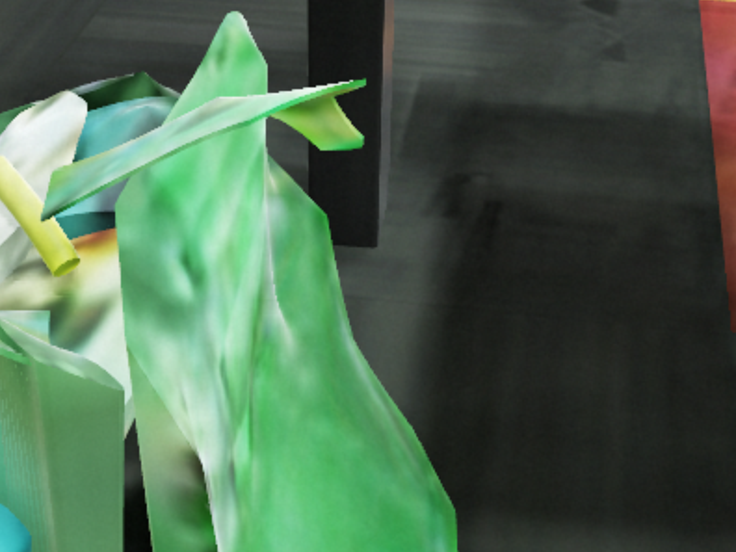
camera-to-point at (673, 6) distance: 149 cm
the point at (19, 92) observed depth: 131 cm
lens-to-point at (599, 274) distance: 107 cm
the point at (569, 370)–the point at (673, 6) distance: 65 cm
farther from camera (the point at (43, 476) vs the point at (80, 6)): The point at (80, 6)
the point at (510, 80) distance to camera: 134 cm
